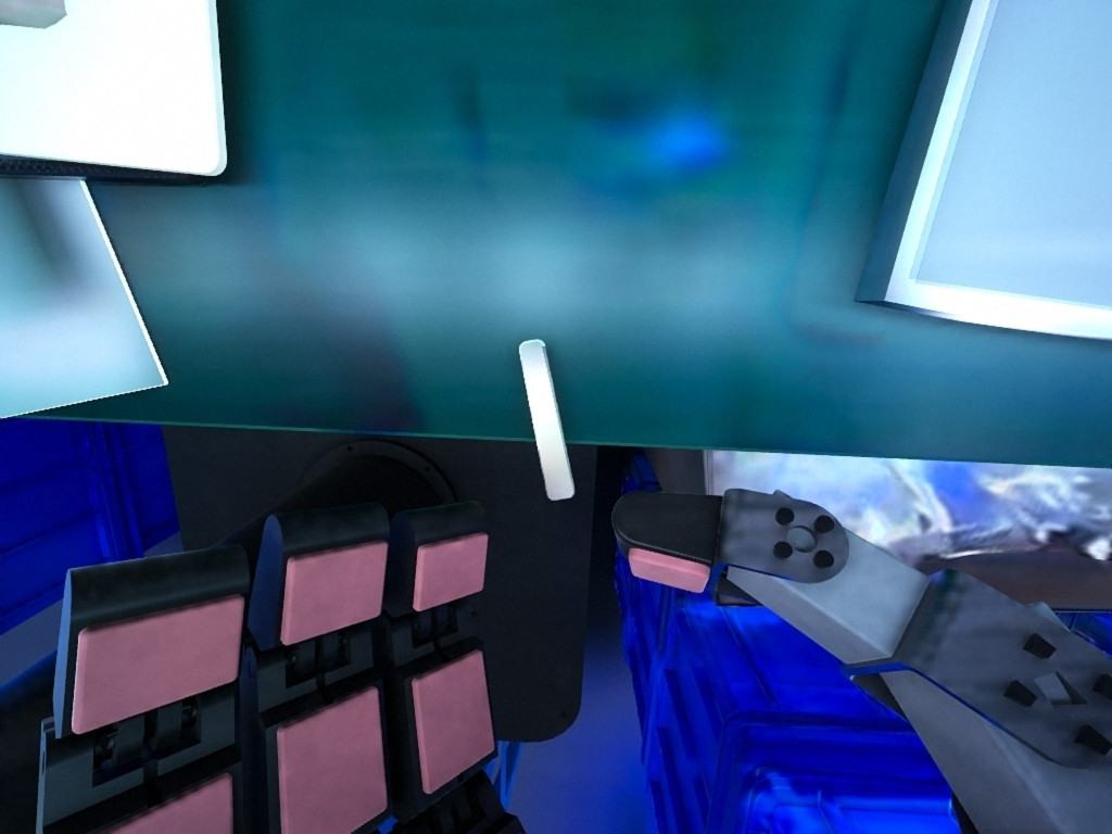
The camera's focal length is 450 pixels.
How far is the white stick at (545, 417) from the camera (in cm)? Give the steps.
Actual size: about 6.7 cm
Opposite edges: (530, 339), (562, 499)
Size in pixels = sqrt((562 - 530)^2 + (499 - 339)^2) = 163 px
Distance from the camera = focal length * actual size / size in pixels = 450 * 6.7 / 163 = 18.5 cm
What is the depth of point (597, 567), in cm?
102.8
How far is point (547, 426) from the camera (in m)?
0.179
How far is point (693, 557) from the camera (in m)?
0.111
